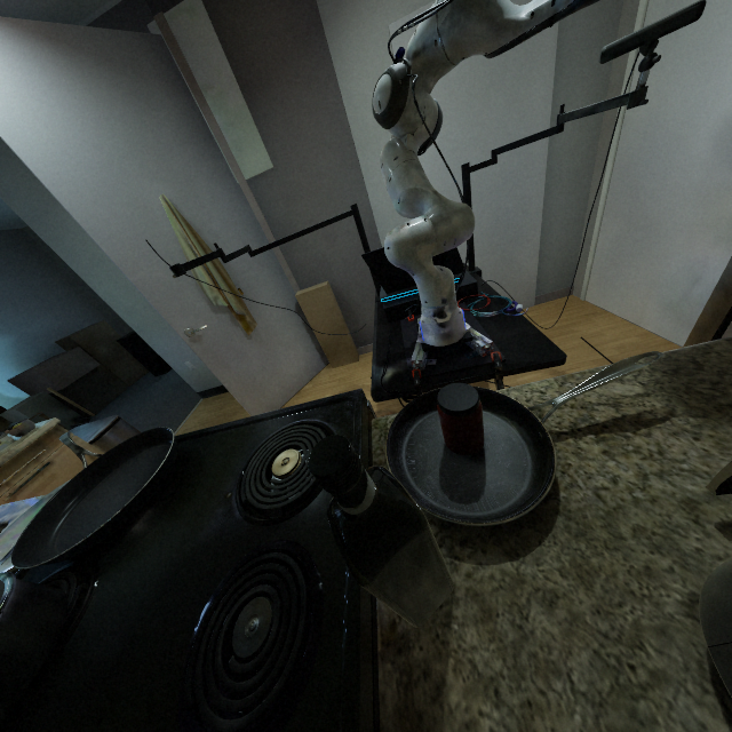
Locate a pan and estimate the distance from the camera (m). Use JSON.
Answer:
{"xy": [515, 440], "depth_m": 0.429}

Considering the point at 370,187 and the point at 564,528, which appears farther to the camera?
the point at 370,187

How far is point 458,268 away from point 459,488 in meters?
1.00

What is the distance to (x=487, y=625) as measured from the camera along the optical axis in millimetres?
277

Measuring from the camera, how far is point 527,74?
1.44 metres

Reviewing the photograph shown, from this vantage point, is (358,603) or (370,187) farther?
(370,187)

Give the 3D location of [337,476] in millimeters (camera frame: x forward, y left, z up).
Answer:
(148, 17, -69)

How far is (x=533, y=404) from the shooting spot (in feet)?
1.57

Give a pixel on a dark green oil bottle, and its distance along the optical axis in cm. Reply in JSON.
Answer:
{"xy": [416, 565], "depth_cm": 21.1}

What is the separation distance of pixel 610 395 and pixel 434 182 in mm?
1914

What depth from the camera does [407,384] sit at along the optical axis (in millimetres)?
809

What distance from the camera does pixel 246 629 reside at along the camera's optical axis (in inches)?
11.71

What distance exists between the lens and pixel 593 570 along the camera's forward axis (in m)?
0.28

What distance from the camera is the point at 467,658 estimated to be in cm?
26.4

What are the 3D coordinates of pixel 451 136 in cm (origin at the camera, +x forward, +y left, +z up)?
(160.2, -57.5, 154.6)

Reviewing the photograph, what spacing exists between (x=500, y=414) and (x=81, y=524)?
3.099ft

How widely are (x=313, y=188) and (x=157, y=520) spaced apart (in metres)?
2.09

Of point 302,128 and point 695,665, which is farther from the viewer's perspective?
point 302,128

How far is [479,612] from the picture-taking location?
0.29 meters
